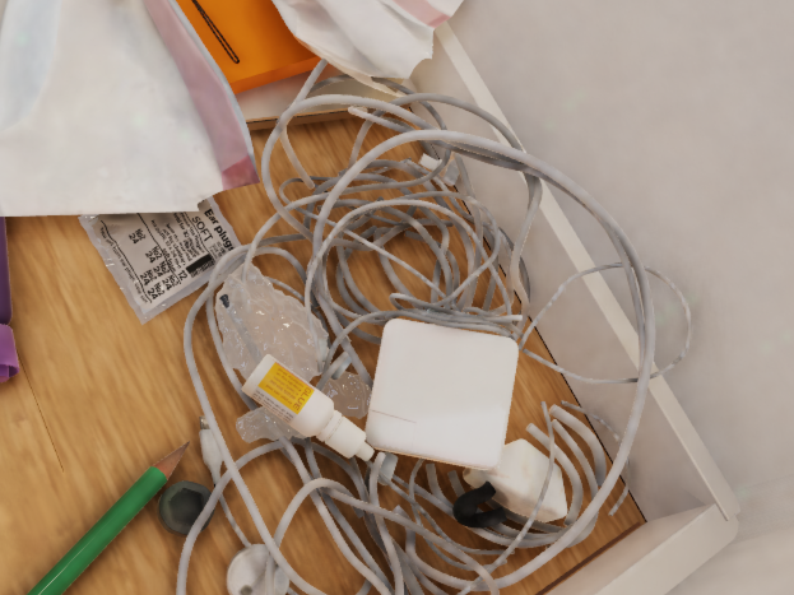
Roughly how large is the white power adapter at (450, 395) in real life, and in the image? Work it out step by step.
Physical span ≈ 7.3 cm
Edges: (373, 381), (509, 406)
Apparent span = sqrt((509 - 373)^2 + (406 - 381)^2) = 138 px
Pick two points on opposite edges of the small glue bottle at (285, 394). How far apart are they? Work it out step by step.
Physical span ≈ 5.0 cm
Edges: (253, 371), (334, 429)
Apparent span = sqrt((334 - 253)^2 + (429 - 371)^2) = 100 px
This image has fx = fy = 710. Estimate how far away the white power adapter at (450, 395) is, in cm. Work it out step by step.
Distance = focal length * physical span / apparent span = 710 * 7.3 / 138 = 37.6 cm
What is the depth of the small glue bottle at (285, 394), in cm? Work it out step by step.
Distance = focal length * physical span / apparent span = 710 * 5.0 / 100 = 35.5 cm
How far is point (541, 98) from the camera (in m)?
0.467
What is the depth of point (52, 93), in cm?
38.1
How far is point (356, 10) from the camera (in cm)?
44.8
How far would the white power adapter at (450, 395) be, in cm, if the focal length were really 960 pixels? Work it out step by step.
Distance = focal length * physical span / apparent span = 960 * 7.3 / 138 = 50.8 cm
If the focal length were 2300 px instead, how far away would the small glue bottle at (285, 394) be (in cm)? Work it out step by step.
Distance = focal length * physical span / apparent span = 2300 * 5.0 / 100 = 115.0 cm
